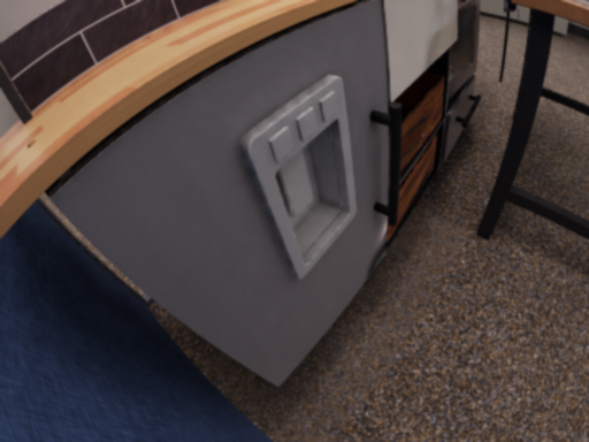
**Question:** At what distance from the camera does the fridge door at (x=245, y=259) appear in cm? Number only.
**Answer:** 25.8

**Question:** At what distance from the camera does the spot at pixel (x=339, y=38) appear in cm? Number only.
**Answer:** 23.2

**Question:** Is the spot at pixel (x=189, y=85) set back farther from the camera than the spot at pixel (x=267, y=195)?
**Answer:** No.

**Question:** am i right that the spot at pixel (x=535, y=313) is further from camera than the spot at pixel (x=268, y=294)
**Answer:** Yes.

**Question:** Which one is closer up, the spot at pixel (x=289, y=355) or the spot at pixel (x=351, y=292)?
**Answer:** spot at pixel (x=289, y=355)

**Question:** Q: distance between the fridge door at (x=245, y=259) and the spot at pixel (x=535, y=313) in cm? Number only.
**Answer:** 59.7

